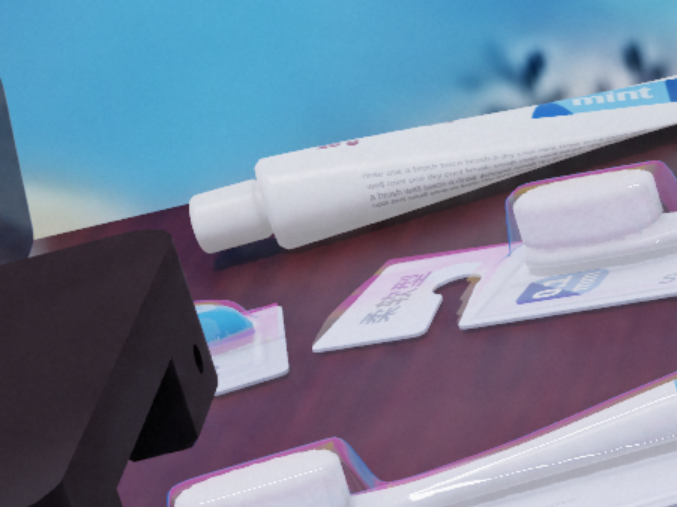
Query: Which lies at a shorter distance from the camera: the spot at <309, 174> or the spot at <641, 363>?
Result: spot at <641, 363>
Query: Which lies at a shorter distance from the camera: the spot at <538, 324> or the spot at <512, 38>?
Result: spot at <538, 324>
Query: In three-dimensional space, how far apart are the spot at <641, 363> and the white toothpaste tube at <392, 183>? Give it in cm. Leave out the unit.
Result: 12.4
